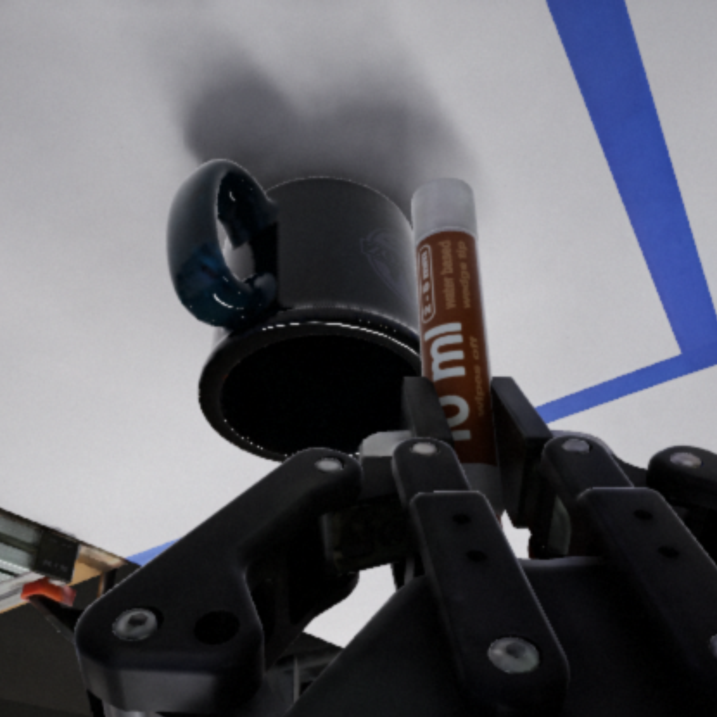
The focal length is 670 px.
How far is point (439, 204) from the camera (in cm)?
17.8
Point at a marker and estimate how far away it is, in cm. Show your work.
Pixel: (453, 329)
Edge pixels: (421, 351), (488, 345)
Apparent size = sqrt((488 - 421)^2 + (351 - 345)^2) = 67 px
Physical size: about 1.6 cm
Depth = focal length * physical size / apparent size = 670 * 1.6 / 67 = 16.0 cm
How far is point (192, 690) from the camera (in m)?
0.080
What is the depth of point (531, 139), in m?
0.287
